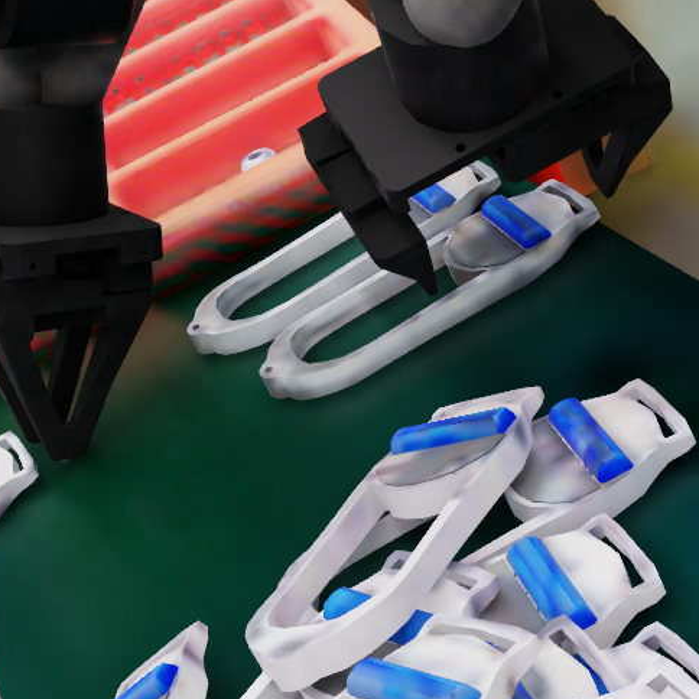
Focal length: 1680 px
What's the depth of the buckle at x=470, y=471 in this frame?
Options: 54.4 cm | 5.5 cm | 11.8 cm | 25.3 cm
54.4 cm
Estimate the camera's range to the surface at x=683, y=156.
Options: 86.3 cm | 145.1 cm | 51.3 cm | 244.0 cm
244.0 cm
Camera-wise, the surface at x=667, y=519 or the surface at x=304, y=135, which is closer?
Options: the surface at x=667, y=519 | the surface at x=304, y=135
the surface at x=667, y=519
